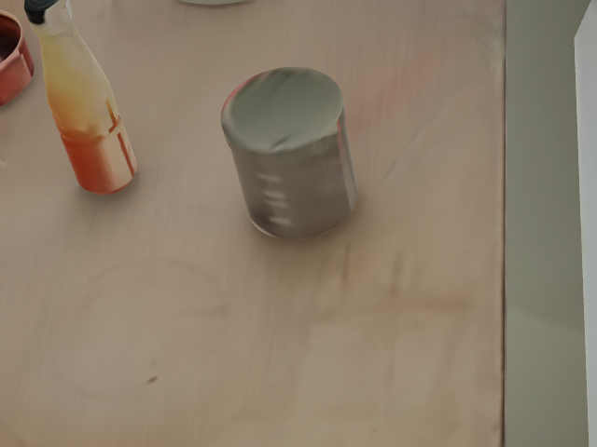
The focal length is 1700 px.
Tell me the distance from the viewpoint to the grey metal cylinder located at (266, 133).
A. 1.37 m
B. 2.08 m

A

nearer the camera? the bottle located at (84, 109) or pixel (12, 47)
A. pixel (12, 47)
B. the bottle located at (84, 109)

B

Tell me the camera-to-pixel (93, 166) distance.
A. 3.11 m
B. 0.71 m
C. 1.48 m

C

